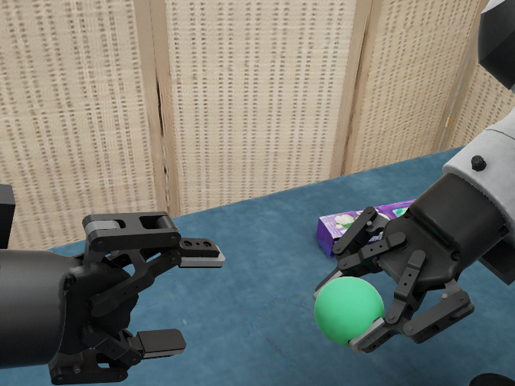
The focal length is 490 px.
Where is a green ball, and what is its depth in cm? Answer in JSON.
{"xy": [349, 317], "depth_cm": 42.7}
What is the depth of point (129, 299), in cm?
34.5
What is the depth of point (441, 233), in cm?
41.5
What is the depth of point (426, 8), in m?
1.22
